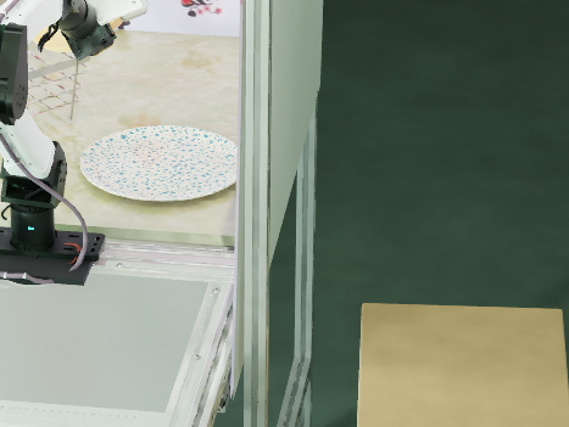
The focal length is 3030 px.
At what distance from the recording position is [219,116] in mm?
4736

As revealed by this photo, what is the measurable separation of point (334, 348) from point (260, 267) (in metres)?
1.64

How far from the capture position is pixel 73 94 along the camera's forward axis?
4689 millimetres

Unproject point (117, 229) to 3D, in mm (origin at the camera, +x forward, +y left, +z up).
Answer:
(4399, 242, -23)

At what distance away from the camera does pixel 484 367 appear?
4.08 m

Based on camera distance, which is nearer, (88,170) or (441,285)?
(88,170)

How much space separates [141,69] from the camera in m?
4.88

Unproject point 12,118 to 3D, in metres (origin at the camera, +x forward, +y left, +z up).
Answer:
(4.040, 0.363, 0.127)

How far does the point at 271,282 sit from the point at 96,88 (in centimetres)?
114.0

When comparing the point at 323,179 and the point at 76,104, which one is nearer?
the point at 76,104

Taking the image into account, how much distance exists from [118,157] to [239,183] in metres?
0.64

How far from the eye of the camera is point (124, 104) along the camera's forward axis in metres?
4.77

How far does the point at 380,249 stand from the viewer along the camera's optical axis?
600.2 cm

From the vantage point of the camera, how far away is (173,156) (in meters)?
4.60

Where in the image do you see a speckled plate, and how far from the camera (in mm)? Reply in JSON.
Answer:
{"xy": [121, 157], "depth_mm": 4593}

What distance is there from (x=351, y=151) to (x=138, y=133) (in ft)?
5.82

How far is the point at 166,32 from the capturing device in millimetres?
5014

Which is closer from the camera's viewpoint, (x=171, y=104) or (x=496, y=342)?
(x=496, y=342)
